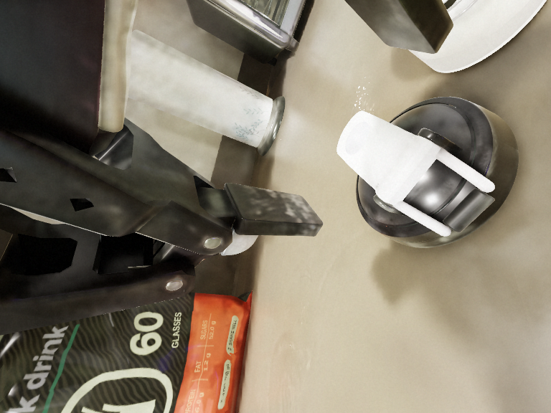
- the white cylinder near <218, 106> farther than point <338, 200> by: 0.26 metres
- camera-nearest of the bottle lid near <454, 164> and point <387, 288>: the bottle lid near <454, 164>
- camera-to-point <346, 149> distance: 0.15 metres
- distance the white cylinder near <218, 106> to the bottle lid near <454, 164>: 0.48 metres
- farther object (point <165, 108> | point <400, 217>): point <165, 108>
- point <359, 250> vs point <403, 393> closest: point <403, 393>
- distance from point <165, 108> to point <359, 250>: 0.50 metres
